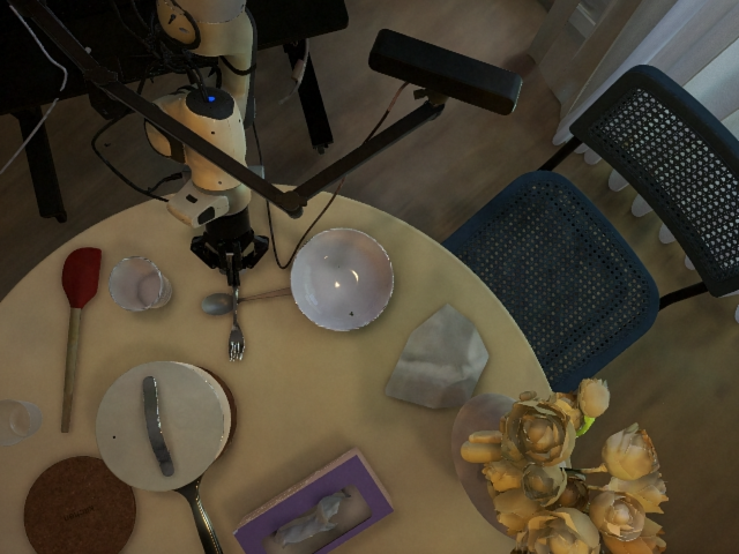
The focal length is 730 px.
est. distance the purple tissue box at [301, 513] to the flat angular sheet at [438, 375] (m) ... 0.32
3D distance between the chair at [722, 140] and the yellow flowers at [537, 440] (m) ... 0.84
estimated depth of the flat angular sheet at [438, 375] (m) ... 1.27
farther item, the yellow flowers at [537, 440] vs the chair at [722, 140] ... chair
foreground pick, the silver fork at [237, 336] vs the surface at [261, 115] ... silver fork at [237, 336]
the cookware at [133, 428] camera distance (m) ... 1.15
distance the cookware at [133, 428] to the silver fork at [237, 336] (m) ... 0.24
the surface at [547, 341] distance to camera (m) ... 1.61
